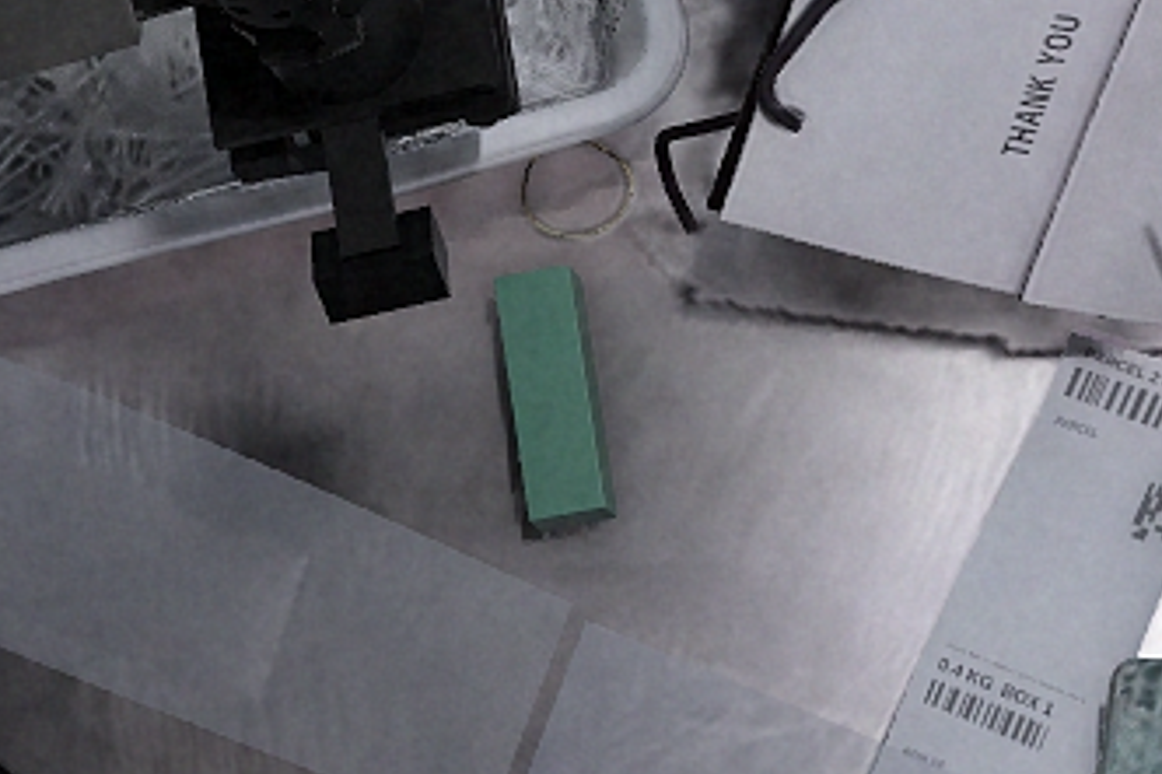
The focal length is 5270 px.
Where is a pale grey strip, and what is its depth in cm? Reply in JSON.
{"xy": [334, 656], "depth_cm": 204.2}
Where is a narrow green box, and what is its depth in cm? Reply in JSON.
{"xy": [554, 292], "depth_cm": 204.5}
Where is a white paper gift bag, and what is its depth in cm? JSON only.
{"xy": [1065, 85], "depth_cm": 197.4}
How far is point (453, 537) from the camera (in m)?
2.056
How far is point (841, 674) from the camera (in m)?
2.040
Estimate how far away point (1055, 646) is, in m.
2.038
